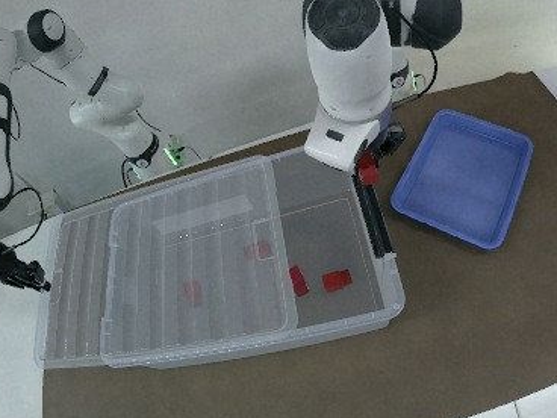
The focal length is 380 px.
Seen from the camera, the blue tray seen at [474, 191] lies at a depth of 79.5 cm.
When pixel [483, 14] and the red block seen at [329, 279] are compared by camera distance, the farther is pixel [483, 14].
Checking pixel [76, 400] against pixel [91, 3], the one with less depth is pixel [76, 400].
